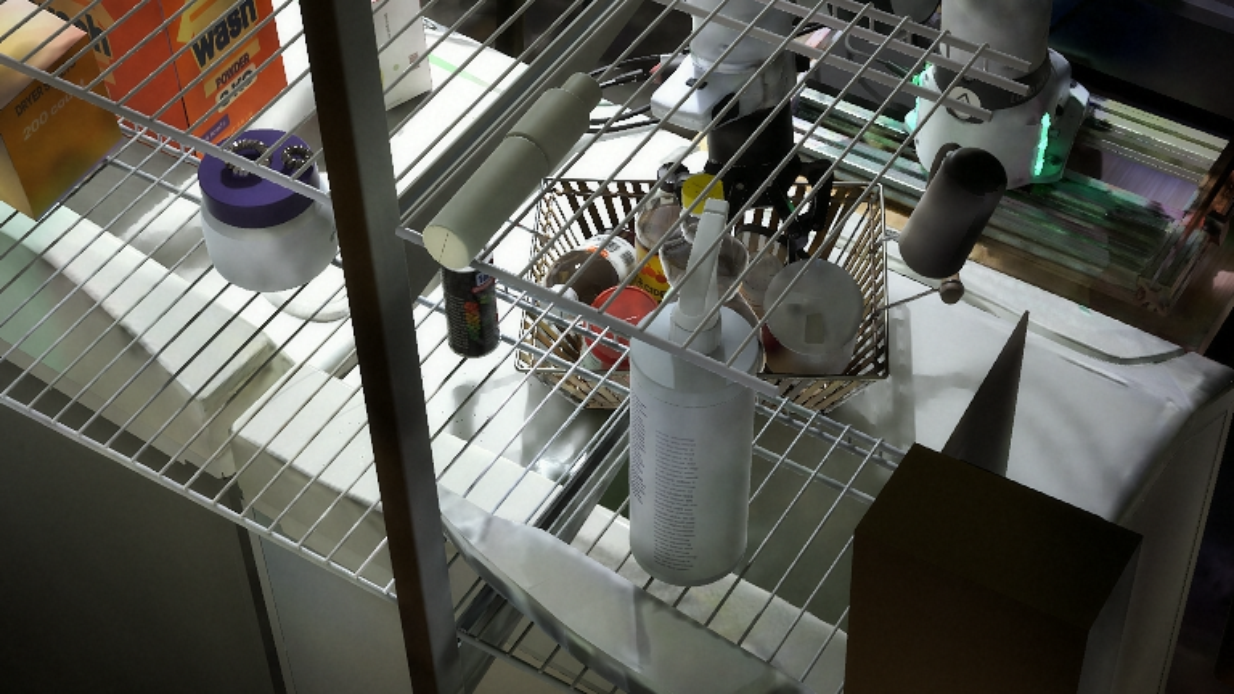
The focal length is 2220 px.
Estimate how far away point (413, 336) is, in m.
1.265
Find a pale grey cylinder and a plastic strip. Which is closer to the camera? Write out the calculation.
Pale grey cylinder: at (526, 156), depth ≈ 119.1 cm
Plastic strip: at (661, 664), depth ≈ 142.6 cm
Comparison: 119.1 < 142.6
Closer: pale grey cylinder
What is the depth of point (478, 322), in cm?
163.3
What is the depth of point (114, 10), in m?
2.174
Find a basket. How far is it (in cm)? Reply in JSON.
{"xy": [809, 400], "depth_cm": 199.2}
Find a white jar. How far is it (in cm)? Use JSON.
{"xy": [256, 270], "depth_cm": 168.7}
